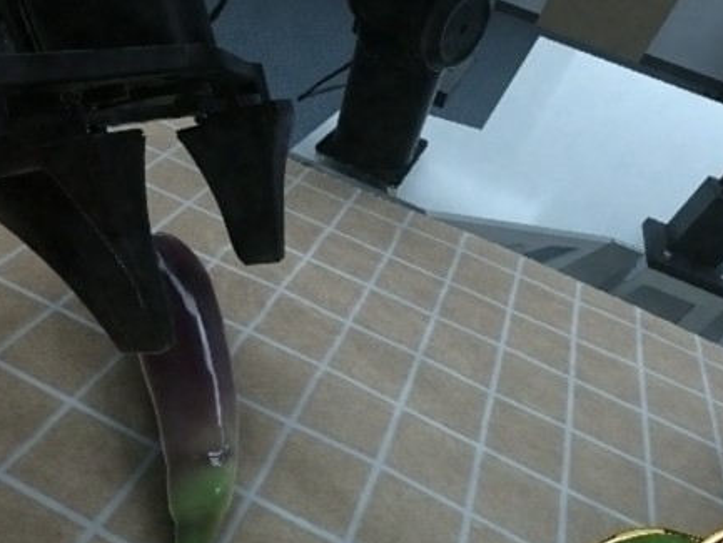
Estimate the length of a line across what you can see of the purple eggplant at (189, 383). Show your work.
True size ≈ 14.7 cm
Opposite edges: (161, 232), (218, 531)
Size in pixels = √((218 - 161)² + (531 - 232)²) = 304 px
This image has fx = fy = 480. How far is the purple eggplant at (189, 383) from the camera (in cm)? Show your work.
Depth = focal length · true size / size in pixels = 480 · 14.7 / 304 = 23.2 cm
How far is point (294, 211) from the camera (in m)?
0.366
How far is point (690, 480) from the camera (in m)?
0.276
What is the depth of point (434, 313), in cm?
32.3
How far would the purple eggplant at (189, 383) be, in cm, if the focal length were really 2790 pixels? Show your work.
Depth = focal length · true size / size in pixels = 2790 · 14.7 / 304 = 134.9 cm
